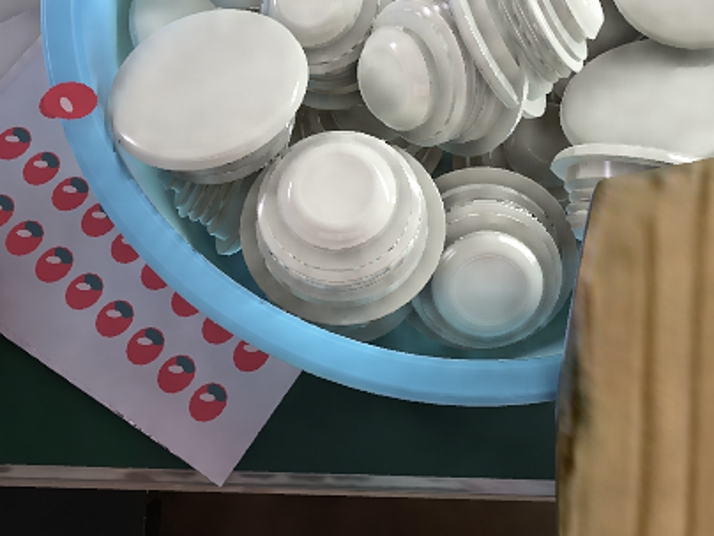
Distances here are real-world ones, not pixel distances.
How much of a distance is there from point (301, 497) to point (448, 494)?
760mm

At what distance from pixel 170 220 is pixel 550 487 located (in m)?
0.233

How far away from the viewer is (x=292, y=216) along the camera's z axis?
375mm

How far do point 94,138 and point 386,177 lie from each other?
4.69 inches

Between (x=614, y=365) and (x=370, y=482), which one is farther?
(x=370, y=482)

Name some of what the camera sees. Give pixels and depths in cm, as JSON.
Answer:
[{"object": "white round lid", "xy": [202, 96], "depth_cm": 39.5}]

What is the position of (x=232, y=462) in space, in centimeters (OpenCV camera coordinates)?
(-6.2, 9.6, 48.9)

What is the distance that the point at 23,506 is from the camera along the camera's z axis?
0.929m

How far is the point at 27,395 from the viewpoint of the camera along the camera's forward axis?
0.491 m

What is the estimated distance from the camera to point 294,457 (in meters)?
0.495

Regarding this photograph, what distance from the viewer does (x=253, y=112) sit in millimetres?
387

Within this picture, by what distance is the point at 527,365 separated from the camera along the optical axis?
38.2 cm

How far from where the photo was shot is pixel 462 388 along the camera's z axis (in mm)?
376

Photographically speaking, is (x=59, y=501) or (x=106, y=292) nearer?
(x=106, y=292)

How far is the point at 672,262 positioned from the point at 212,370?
238mm

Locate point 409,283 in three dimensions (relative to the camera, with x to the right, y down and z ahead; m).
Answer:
(0.021, 0.006, 0.403)

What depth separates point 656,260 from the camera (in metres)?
0.366

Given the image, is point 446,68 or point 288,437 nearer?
point 446,68
